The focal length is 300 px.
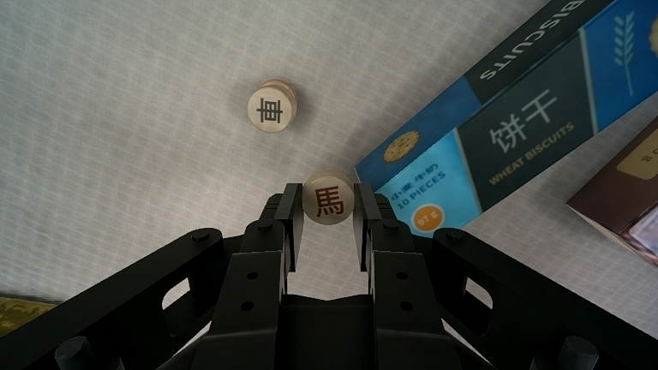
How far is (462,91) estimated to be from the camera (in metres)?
0.17

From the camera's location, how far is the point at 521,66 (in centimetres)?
14.5

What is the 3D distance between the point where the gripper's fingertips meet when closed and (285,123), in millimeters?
57

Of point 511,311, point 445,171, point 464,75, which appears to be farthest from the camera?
point 464,75

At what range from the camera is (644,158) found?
0.609 ft

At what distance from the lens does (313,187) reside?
13.3 cm

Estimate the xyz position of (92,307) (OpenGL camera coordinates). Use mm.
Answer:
(-51, -26, -65)

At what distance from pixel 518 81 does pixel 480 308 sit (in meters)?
0.11

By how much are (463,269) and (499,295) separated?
0.035 feet

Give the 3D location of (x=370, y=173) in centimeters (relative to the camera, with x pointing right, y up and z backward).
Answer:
(2.5, 0.7, -18.1)

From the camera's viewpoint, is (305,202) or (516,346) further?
(305,202)

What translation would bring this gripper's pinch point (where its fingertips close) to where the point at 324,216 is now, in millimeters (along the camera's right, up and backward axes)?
(-2, -4, -3)

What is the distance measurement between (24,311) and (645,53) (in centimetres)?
41.9

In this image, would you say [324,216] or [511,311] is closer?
[511,311]

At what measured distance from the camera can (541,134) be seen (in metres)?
0.15

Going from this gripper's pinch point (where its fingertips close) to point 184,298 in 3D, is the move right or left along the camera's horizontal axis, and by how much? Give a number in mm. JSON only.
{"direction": "left", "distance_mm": 45}

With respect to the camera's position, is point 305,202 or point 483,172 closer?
point 305,202

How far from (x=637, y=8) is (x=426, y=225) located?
0.433 feet

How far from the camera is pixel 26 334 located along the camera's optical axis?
0.06m

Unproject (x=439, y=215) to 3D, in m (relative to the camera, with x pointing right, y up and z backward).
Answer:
(0.061, -0.017, -0.168)

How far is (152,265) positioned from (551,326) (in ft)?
0.31

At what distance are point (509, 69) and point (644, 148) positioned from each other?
11.9 cm

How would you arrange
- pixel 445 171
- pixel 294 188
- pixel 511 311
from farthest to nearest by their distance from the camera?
1. pixel 445 171
2. pixel 294 188
3. pixel 511 311

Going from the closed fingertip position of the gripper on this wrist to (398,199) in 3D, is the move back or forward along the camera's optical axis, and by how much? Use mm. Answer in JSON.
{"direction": "forward", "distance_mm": 28}

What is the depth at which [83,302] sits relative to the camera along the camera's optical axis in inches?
2.60

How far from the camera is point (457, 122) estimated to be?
0.15 metres

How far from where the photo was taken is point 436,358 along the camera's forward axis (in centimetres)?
4.5
